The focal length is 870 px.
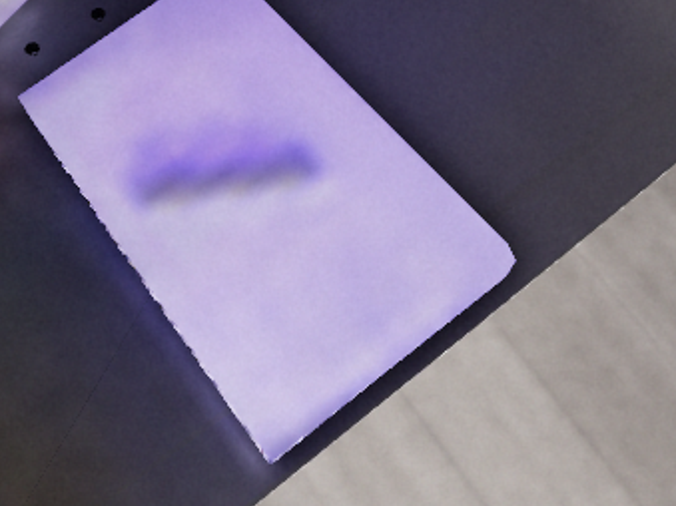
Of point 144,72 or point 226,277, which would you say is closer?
point 226,277

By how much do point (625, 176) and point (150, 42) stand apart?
0.18m

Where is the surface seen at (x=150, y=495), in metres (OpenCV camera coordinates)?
(-0.057, 0.073, 0.277)

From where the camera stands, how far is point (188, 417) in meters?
0.28

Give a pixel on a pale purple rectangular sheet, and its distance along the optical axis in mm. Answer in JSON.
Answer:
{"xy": [206, 170], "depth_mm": 297}

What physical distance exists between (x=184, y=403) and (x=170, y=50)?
123mm

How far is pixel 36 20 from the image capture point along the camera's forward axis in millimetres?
323

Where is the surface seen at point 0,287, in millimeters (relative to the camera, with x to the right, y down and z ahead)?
(-110, 11, 292)

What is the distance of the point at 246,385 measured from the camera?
10.87 inches

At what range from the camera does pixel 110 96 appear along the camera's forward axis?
0.994 feet

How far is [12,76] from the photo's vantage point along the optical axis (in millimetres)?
316

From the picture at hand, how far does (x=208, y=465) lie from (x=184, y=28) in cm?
15.1

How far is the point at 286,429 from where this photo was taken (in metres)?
0.27

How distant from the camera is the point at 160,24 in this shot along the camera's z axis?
1.026 ft

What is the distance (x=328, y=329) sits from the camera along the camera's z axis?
0.929 ft

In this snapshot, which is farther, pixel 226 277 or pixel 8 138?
pixel 8 138

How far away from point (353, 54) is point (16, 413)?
16.9 cm

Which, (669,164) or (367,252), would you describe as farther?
(669,164)
